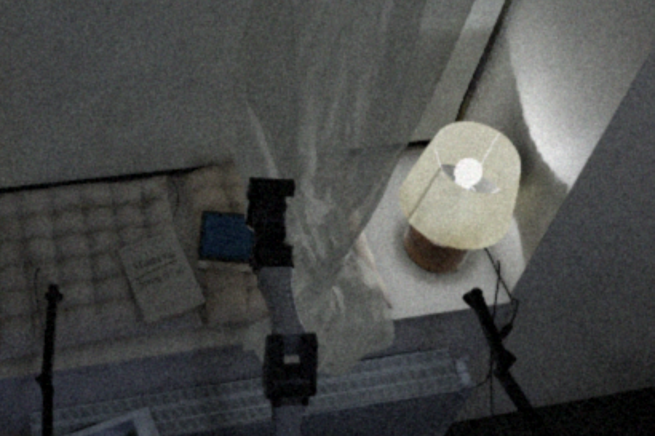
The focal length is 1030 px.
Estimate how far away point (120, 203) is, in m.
2.448
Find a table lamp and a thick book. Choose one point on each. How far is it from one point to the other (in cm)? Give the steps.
Table lamp: pixel (440, 230), depth: about 229.4 cm
Thick book: pixel (163, 256), depth: about 233.7 cm
Offset across the image: about 62.0 cm
Depth offset = 233.7 - 229.4 = 4.3 cm
Distance = sqrt(offset across the image^2 + depth offset^2) = sqrt(62.0^2 + 4.3^2) = 62.1 cm
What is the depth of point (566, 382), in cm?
303.2
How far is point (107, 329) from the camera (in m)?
2.274
